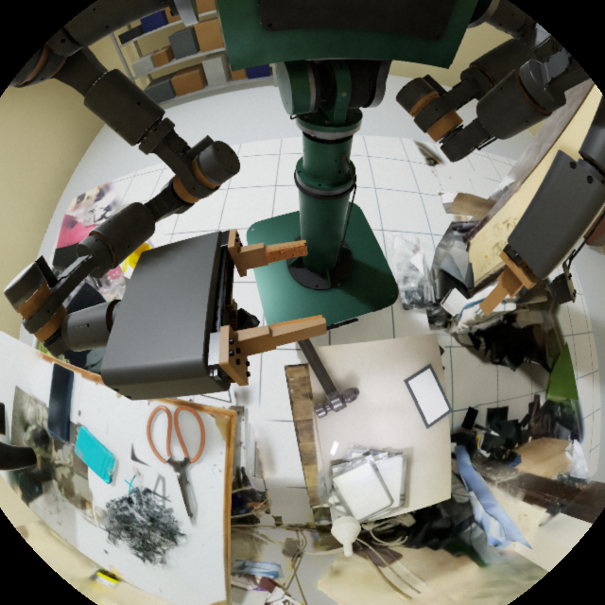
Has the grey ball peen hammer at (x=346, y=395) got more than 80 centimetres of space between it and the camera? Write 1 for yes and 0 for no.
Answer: 0
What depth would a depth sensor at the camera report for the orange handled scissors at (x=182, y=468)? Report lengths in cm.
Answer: 29.6 centimetres
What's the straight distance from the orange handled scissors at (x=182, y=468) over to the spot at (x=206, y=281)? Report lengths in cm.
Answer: 31.7 centimetres
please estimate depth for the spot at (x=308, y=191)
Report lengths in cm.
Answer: 51.4 centimetres
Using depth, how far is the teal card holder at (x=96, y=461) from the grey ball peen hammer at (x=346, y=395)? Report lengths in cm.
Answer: 48.6 centimetres
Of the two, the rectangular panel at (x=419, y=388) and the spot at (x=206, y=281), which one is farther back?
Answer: the rectangular panel at (x=419, y=388)
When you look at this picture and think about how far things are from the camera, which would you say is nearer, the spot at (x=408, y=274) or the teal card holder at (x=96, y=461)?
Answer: the teal card holder at (x=96, y=461)
